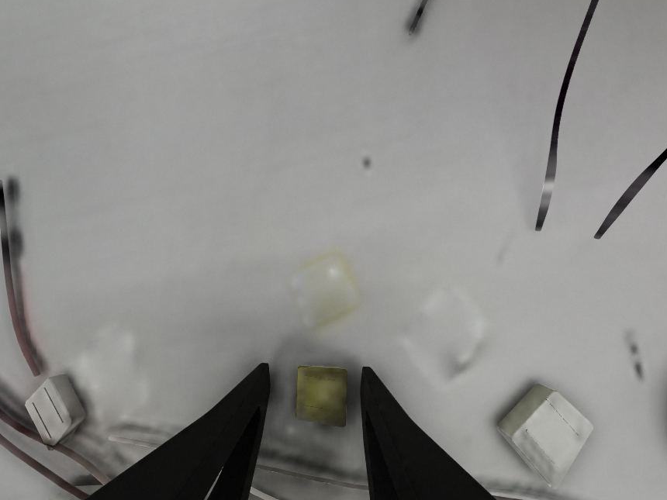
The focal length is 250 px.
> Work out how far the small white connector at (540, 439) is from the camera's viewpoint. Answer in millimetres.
Approx. 90mm.
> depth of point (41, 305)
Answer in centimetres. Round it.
Approx. 10cm.
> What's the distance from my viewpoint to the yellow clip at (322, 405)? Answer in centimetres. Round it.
Approx. 10cm.
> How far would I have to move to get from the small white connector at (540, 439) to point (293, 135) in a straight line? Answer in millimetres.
Approx. 156mm.
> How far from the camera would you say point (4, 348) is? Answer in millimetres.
Approx. 100mm.
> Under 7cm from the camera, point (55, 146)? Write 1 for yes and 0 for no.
0
